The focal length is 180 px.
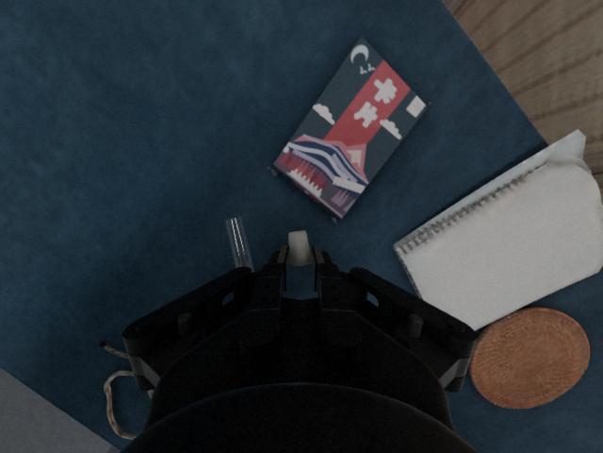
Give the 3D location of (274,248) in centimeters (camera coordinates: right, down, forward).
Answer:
(-3.3, 2.8, 22.2)

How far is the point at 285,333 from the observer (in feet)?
0.21

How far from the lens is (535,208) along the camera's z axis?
0.20 m

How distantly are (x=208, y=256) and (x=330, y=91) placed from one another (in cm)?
23.1

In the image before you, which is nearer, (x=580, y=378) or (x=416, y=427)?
(x=416, y=427)

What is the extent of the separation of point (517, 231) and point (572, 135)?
103 mm

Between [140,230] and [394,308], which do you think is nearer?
[394,308]

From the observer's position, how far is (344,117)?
0.603 ft

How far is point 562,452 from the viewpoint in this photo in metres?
0.27

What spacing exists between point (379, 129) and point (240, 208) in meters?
0.17

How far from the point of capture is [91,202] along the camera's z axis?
0.21 metres

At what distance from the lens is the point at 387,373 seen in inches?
2.05

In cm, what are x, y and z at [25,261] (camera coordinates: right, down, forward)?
(-34.6, 4.4, 22.4)

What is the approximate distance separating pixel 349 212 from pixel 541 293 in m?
0.26

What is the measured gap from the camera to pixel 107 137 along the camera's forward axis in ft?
0.66

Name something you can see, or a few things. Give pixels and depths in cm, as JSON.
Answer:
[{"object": "brown woven round coaster", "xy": [520, 375], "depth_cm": 24.3}, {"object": "white tapered cylinder", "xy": [298, 245], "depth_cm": 14.6}, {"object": "glass test tube", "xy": [233, 228], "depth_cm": 19.8}, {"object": "white spiral notebook", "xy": [529, 212], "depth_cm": 19.9}]

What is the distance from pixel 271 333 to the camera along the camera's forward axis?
5.5cm

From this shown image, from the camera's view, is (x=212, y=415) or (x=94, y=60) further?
(x=94, y=60)
